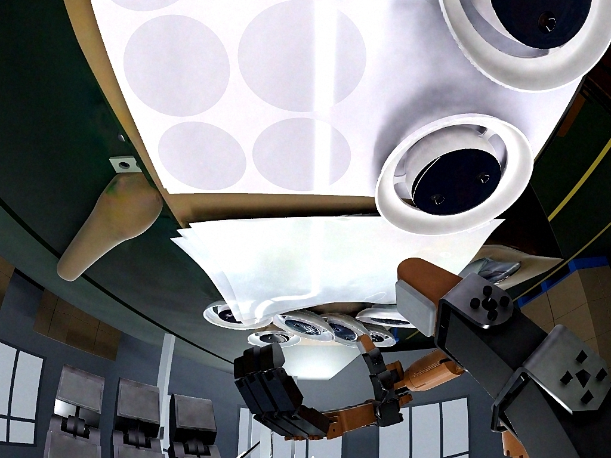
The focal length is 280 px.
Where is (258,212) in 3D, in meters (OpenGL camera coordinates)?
(-0.053, 0.019, -0.309)

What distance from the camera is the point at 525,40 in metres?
0.099

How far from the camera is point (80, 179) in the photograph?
0.920 ft

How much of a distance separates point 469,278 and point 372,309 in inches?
17.54

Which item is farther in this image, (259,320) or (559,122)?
(259,320)

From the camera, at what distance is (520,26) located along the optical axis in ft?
0.304

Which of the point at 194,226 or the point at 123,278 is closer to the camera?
the point at 194,226

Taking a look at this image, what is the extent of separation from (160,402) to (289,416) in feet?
2.944

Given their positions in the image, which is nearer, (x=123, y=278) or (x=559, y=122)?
(x=559, y=122)

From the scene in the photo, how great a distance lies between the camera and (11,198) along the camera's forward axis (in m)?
0.306

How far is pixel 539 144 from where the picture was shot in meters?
0.192

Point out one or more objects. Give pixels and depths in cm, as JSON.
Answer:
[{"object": "grey circle", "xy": [322, 39], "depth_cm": 14.6}]

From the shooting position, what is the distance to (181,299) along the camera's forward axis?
64.8cm

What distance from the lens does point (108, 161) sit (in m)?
0.259

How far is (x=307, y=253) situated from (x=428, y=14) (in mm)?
293

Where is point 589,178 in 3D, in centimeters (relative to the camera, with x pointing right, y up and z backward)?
(173.1, 30.7, -105.4)

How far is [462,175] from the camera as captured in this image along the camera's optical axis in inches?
7.71

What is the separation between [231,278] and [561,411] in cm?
42.7
